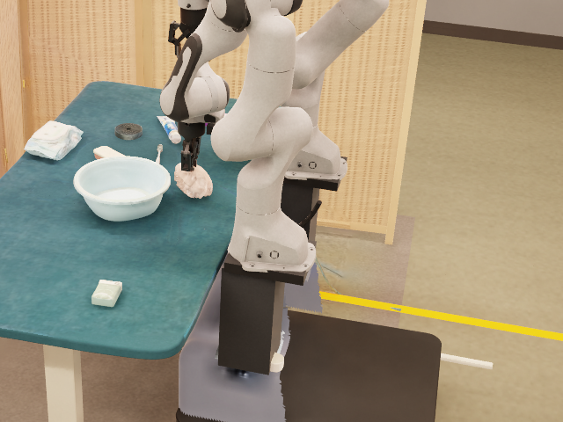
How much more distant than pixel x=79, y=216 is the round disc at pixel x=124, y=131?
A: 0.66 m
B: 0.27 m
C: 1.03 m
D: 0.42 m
D
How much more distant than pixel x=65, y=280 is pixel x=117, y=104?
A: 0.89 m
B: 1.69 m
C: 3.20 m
A
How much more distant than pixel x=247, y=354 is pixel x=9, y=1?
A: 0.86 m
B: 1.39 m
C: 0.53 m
A
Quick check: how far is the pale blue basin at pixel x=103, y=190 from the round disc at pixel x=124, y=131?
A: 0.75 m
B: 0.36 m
B
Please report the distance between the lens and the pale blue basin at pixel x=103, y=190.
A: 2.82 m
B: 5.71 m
A
